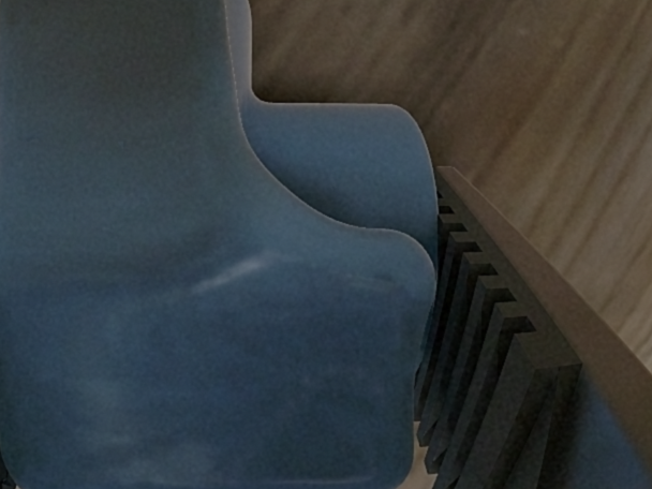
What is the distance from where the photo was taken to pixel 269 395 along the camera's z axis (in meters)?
0.042

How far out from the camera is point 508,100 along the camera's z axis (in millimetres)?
95

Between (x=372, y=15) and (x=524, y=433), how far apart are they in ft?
0.243

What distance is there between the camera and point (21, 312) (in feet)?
0.112

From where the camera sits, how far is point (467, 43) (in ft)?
0.302

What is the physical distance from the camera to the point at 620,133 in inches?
3.94

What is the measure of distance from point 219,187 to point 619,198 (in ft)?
0.317

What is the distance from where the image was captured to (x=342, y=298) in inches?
1.50

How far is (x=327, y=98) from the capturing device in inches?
3.59

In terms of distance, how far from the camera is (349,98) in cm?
9.2

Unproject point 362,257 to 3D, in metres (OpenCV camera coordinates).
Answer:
(0.003, 0.001, 0.038)

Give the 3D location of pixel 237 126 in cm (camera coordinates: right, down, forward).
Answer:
(-0.6, -0.9, 3.9)

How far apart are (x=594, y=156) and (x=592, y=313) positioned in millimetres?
72

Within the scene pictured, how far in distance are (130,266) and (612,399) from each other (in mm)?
34

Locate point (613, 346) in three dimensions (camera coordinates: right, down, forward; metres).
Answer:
(0.022, 0.008, 0.037)

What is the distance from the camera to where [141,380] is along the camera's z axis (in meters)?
0.038
